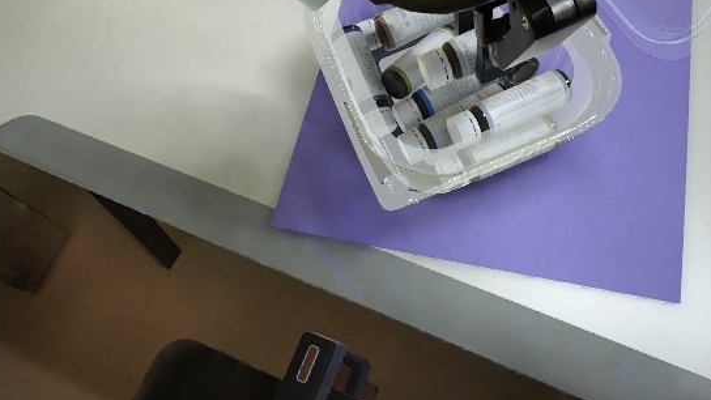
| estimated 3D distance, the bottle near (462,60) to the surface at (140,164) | 25.5 centimetres |
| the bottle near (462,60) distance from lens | 30.9 centimetres |
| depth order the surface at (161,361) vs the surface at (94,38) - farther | the surface at (94,38) |
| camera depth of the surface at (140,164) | 42.0 centimetres |
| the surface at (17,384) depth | 113.1 centimetres |
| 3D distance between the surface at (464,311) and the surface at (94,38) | 38.5 centimetres |
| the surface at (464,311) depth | 34.1 centimetres |
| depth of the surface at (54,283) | 121.1 centimetres |
